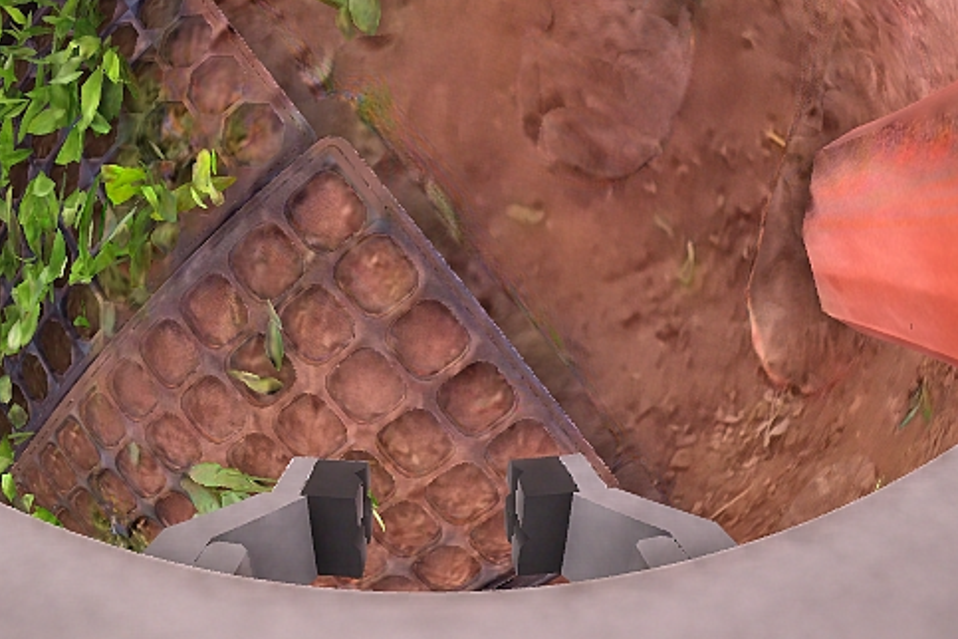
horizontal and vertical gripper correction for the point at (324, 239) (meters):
left: 0.06, up: 0.05
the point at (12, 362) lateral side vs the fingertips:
left
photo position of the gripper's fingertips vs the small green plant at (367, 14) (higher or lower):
lower
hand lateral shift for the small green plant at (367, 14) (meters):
left: 0.04
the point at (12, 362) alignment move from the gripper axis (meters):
left: 0.33, down: 0.04
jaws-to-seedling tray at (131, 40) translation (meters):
left: 0.20, up: 0.19, forward: 0.16
